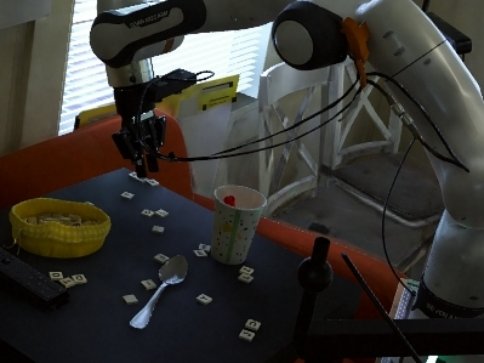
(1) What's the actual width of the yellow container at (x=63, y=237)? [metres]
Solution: ~0.15 m
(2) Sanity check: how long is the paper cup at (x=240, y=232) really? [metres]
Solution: ~0.13 m
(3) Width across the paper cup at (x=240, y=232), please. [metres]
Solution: ~0.07 m
